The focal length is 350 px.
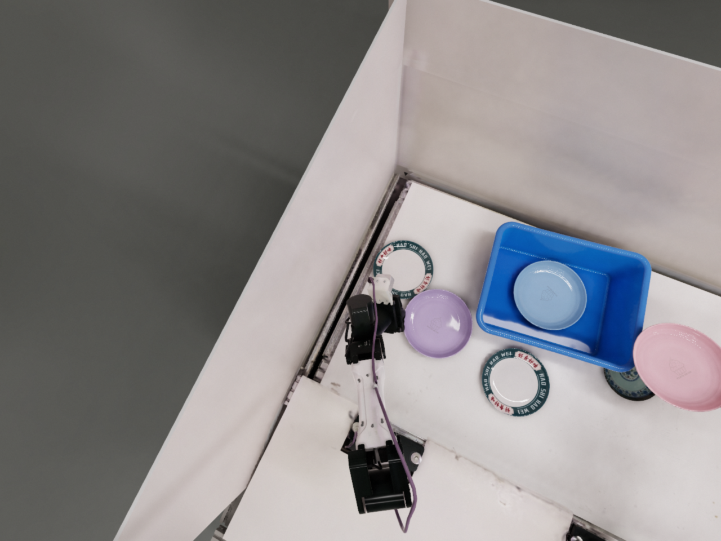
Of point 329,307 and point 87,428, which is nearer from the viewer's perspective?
point 329,307

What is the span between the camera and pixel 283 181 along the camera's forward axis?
6.677 ft

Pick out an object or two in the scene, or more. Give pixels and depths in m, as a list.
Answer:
- purple plate [441,329]: 1.033 m
- pink plate [660,347]: 0.845 m
- white plate [521,395]: 0.981 m
- light blue plate [546,305]: 1.018 m

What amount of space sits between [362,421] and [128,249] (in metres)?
1.97

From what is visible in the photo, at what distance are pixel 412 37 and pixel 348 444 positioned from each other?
1010 mm

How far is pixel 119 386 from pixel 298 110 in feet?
6.01

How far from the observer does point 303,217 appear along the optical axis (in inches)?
22.59

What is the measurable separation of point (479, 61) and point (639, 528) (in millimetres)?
1179

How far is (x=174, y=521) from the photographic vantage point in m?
0.59

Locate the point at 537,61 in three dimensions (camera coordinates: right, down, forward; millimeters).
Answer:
(306, -361, 612)

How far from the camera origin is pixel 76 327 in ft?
6.38

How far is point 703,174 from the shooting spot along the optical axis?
2.215ft

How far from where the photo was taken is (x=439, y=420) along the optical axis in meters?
0.99

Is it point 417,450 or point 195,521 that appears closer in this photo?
point 195,521

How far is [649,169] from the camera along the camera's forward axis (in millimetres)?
719

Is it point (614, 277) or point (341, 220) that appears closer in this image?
point (341, 220)

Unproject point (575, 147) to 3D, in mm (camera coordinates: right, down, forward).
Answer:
(460, -261, 754)

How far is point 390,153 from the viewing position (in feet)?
3.37
